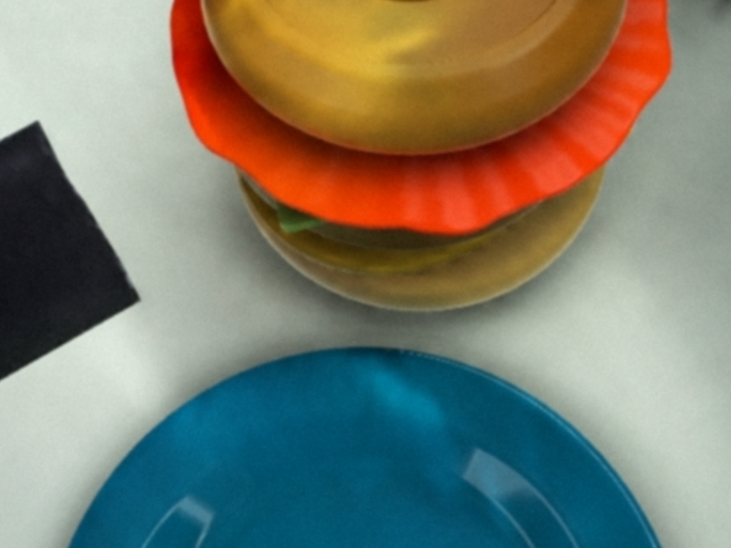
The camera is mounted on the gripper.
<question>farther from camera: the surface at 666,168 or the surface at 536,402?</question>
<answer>The surface at 666,168.</answer>
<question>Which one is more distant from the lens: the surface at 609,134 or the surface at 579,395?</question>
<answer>The surface at 579,395.</answer>
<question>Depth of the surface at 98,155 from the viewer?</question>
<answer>23.0 centimeters.</answer>
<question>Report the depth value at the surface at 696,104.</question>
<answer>22.9 centimeters.</answer>
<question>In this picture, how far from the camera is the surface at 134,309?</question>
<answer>21.3 centimeters.</answer>
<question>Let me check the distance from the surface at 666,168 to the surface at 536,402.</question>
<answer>6.1 centimeters.</answer>
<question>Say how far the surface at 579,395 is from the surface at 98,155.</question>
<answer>10.7 centimeters.</answer>
